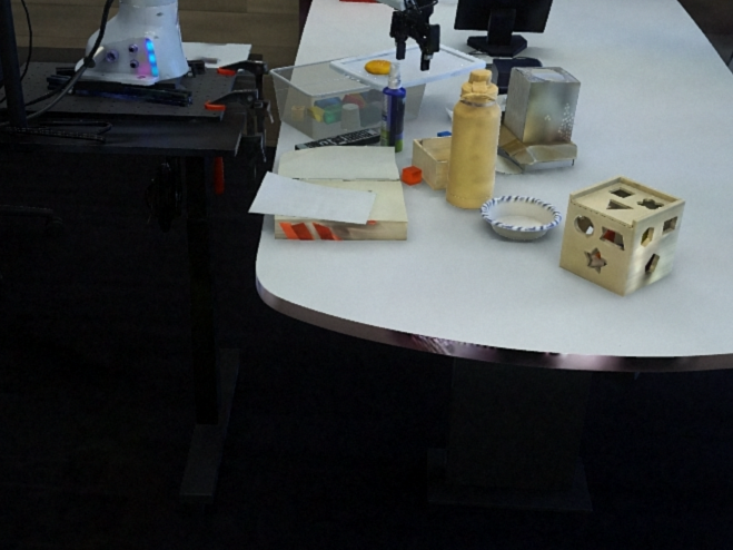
Let me know the depth of the water bottle at (464, 178). (Unit: centimetres) Leave out the unit.
204
Given 100 cm, is point (337, 199) nearer the camera than that?
Nope
Give the depth of the cardboard box at (537, 153) relative to the camera. (Unit: centimetres) Leave out the unit.
222
which one is more distant the grey tissue box at (545, 88) or point (323, 432)
point (323, 432)
Looking at this photo, what's the depth of the black display at (521, 15) (centimetres)? Leave out the unit.
299
I need to know which is nearer the camera, the wooden shape sorter cube at (632, 199) or point (138, 443).
wooden shape sorter cube at (632, 199)
How far from the camera would you say the white paper at (320, 206) is (centimetres)? Leave out the unit.
195
Give me the direct distance from the water bottle at (464, 178) to the black display at (521, 15). (Unit: centimetres) Leave out the unit.
112
